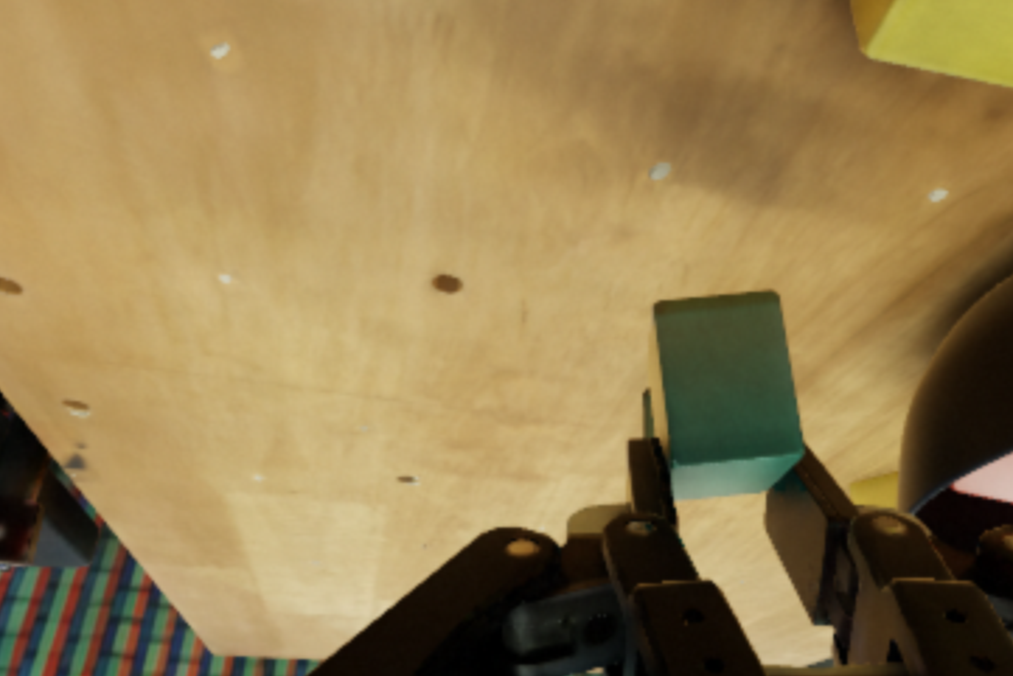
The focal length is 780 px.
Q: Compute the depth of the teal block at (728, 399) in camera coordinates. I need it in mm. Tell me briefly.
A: The camera sees the teal block at (728, 399) at a depth of 143 millimetres.
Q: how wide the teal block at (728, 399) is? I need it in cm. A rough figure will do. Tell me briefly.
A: The teal block at (728, 399) is roughly 3 centimetres across.
